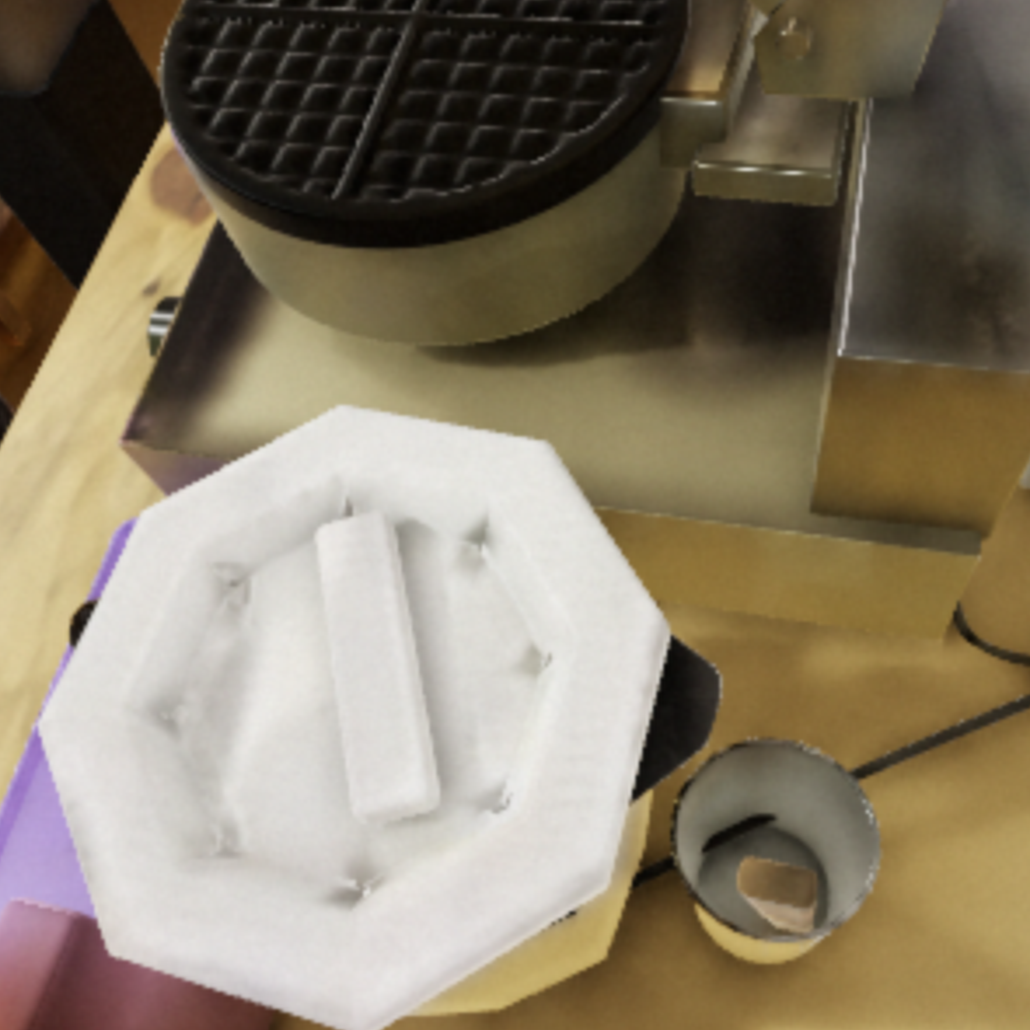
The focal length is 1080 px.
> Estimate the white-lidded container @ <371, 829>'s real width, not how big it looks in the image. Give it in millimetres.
138 millimetres
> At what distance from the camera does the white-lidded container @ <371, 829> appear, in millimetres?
230 millimetres
